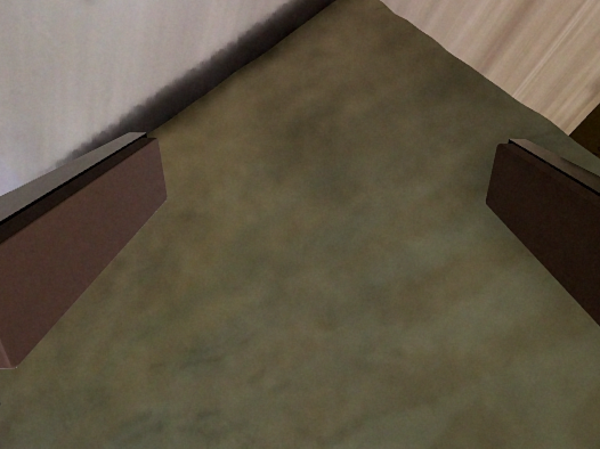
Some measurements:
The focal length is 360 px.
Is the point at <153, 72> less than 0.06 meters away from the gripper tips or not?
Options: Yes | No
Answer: No
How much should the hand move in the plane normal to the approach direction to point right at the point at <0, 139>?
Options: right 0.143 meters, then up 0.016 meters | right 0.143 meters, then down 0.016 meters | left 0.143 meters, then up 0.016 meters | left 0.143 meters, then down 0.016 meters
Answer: left 0.143 meters, then down 0.016 meters
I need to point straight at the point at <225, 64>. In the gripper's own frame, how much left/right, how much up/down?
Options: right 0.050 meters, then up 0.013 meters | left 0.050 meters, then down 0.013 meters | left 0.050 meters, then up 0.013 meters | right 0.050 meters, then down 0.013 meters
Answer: left 0.050 meters, then up 0.013 meters
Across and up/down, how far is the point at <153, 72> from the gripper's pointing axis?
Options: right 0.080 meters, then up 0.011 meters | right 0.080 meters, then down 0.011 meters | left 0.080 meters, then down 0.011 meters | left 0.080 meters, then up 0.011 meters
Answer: left 0.080 meters, then up 0.011 meters
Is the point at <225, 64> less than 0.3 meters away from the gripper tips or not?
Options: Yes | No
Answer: Yes
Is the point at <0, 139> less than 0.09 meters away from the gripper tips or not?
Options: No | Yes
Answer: No
